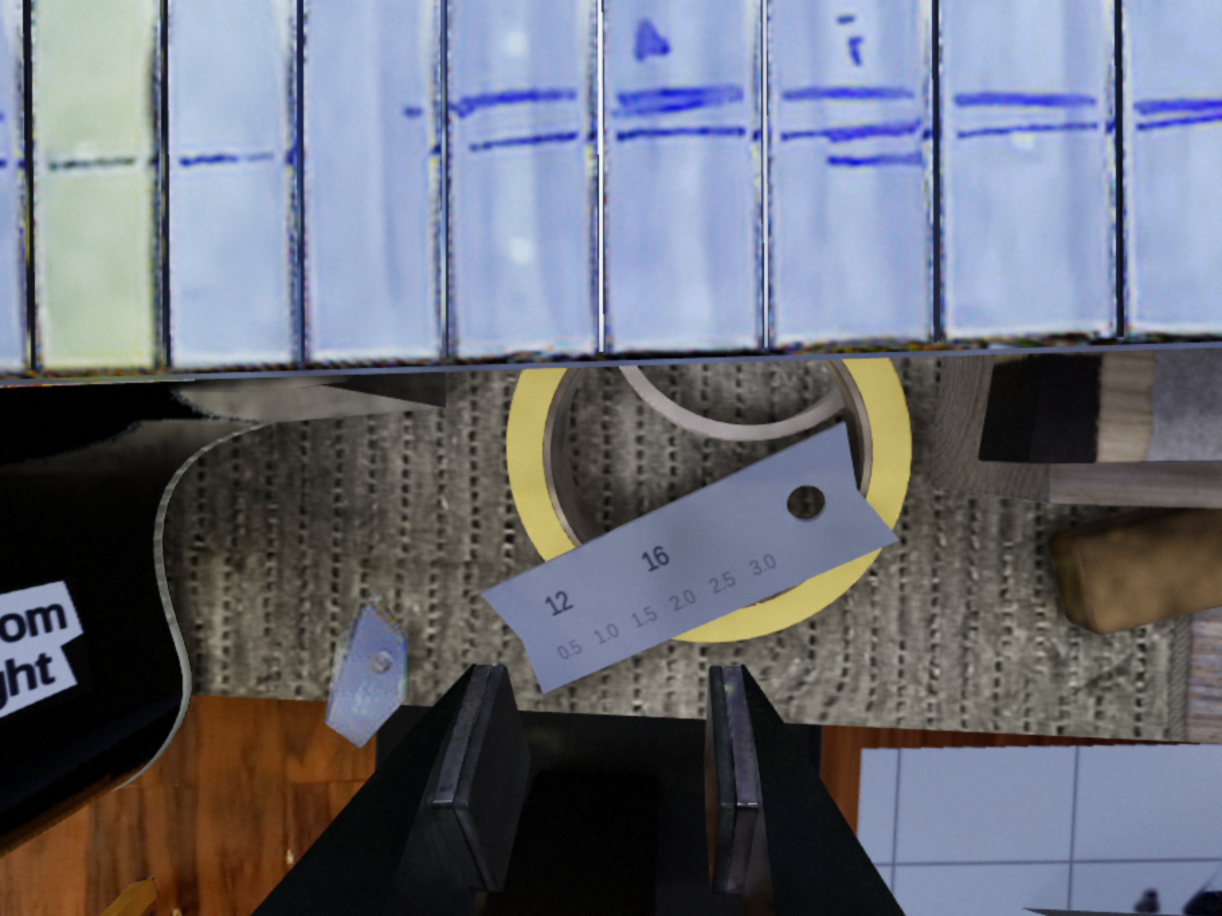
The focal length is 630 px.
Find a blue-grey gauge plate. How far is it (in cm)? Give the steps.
Location: (576, 606)
Opposite edges: (522, 640), (856, 487)
Span in pixels = √((856 - 522)² + (640 - 487)²) = 367 px
Real span ≈ 9.3 cm
Depth = focal length · real span / span in pixels = 630 · 9.3 / 367 = 16.0 cm
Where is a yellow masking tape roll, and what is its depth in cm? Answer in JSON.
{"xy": [541, 496], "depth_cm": 15.6}
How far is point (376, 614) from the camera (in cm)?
17.8
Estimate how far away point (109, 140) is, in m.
0.08
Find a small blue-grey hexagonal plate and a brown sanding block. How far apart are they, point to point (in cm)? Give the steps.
Small blue-grey hexagonal plate: at (365, 691), depth ≈ 17.9 cm
Brown sanding block: at (1095, 575), depth ≈ 16.6 cm
Gap in the image plane ≈ 20.1 cm
Depth gap = 17.9 - 16.6 = 1.3 cm
Straight-line distance = √(gap in the image plane² + depth gap²) = √(20.1² + 1.3²) = 20.1 cm
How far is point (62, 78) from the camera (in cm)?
7.8
